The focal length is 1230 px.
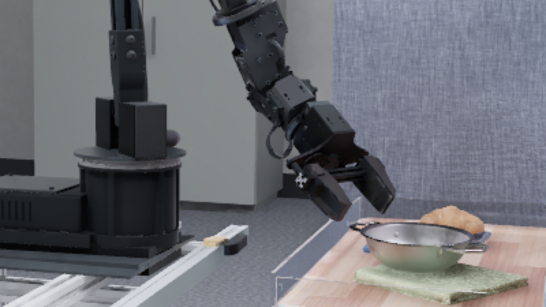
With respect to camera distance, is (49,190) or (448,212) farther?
(448,212)

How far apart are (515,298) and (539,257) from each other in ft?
0.55

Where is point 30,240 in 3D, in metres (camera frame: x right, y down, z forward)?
(-0.221, 0.080, 1.115)

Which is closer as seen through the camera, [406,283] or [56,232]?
[406,283]

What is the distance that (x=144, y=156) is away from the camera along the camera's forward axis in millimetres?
1081

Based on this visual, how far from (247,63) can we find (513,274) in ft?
1.04

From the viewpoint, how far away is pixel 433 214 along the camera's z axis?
1262 mm

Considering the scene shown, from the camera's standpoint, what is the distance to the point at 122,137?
1.10 metres

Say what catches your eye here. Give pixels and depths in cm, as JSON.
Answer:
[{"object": "silver metal container", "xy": [422, 250], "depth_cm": 100.8}]

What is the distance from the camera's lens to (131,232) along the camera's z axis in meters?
1.10

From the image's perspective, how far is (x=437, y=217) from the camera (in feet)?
4.13

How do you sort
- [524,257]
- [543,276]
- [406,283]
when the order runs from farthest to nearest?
[524,257]
[543,276]
[406,283]

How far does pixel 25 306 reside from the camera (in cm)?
94.7

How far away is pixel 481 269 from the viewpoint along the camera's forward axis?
105.6cm

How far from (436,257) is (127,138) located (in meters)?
0.29

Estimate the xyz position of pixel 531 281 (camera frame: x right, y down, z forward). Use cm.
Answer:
(22.0, 10.9, 105.2)

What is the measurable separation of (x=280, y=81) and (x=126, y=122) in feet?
0.49

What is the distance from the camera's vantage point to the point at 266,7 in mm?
1159
